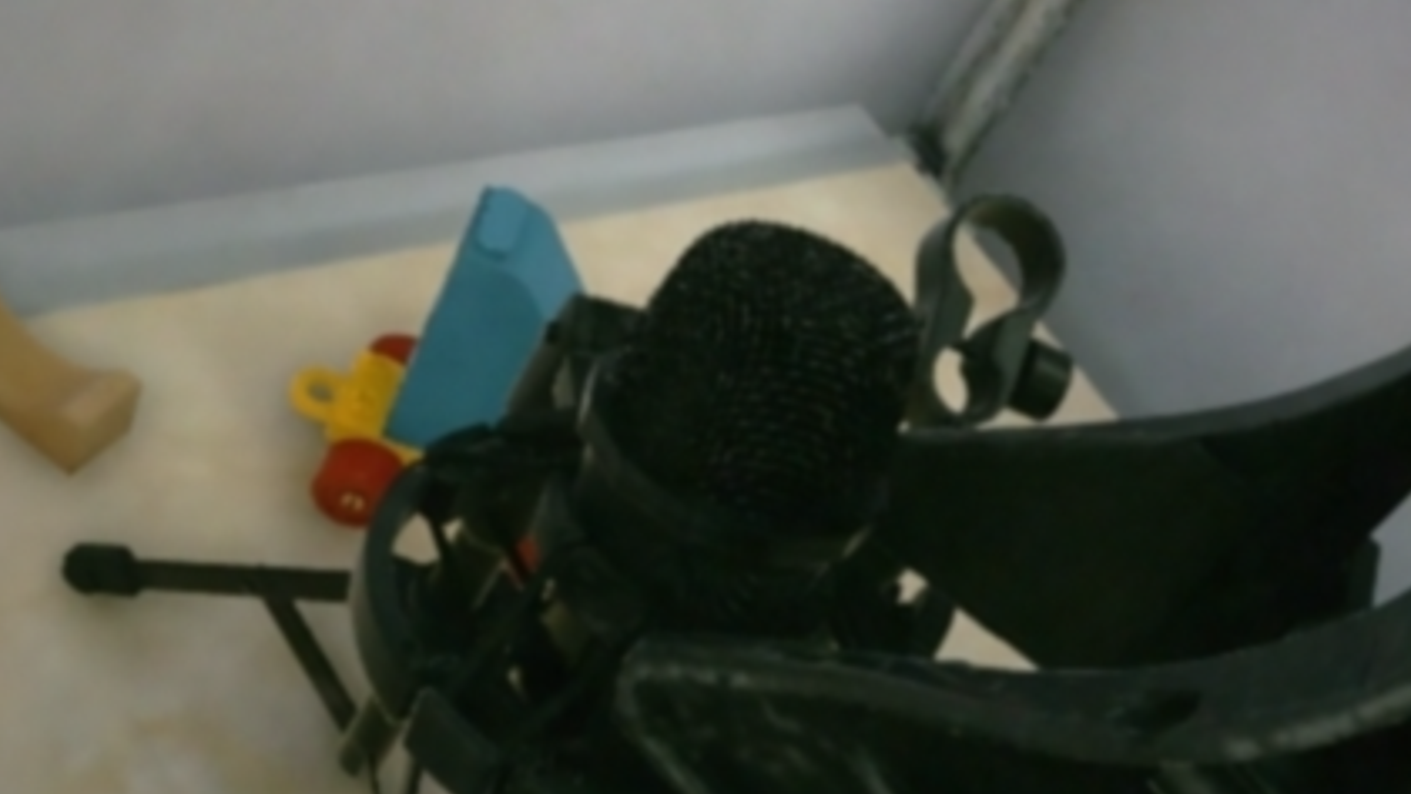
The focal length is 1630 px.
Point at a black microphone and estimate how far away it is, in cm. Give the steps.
Location: (739, 470)
Edge pixels: (698, 616), (785, 224)
Apparent size = √((785 − 698)² + (616 − 224)²) = 402 px
Real size ≈ 6.1 cm
Distance from the camera = focal length × real size / apparent size = 1630 × 6.1 / 402 = 24.7 cm
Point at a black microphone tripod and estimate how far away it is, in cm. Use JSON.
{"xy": [410, 648], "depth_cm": 24.0}
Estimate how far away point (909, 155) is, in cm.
82.2
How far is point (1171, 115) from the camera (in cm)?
75.4
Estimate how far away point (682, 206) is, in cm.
69.6
